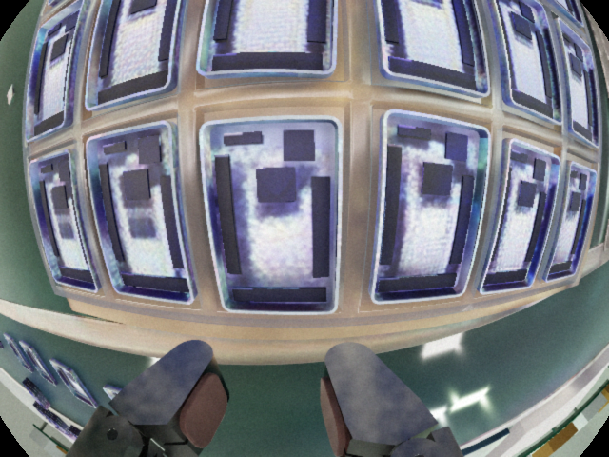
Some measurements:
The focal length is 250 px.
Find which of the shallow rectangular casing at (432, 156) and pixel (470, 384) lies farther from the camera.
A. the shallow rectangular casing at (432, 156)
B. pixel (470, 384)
B.
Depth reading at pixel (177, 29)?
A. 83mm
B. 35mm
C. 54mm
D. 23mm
A.
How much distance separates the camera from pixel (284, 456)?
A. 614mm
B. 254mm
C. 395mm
B.
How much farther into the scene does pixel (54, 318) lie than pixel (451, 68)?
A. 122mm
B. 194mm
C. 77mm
C.
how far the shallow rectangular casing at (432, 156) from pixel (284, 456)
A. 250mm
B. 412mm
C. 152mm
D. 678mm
B.
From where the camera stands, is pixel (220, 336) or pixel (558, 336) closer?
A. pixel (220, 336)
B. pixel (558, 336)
A.
